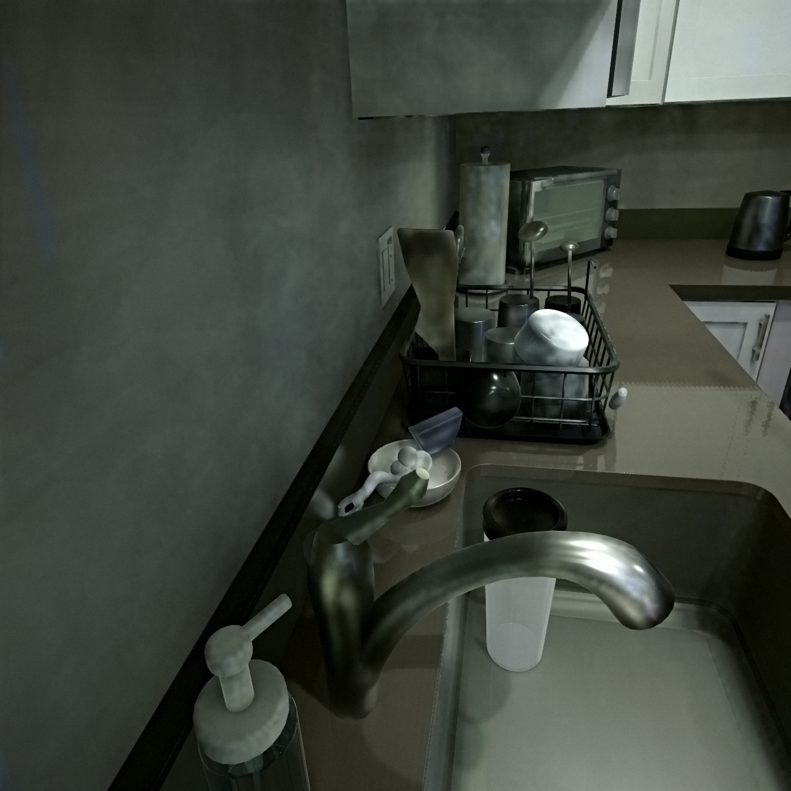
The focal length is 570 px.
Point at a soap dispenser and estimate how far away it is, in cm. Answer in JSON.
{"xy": [245, 751], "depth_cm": 32.7}
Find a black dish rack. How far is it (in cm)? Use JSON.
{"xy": [515, 400], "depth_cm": 79.5}
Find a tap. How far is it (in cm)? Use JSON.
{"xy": [395, 503], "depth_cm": 37.7}
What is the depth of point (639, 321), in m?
1.28
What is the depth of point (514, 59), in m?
0.64
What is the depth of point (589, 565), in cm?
36.0
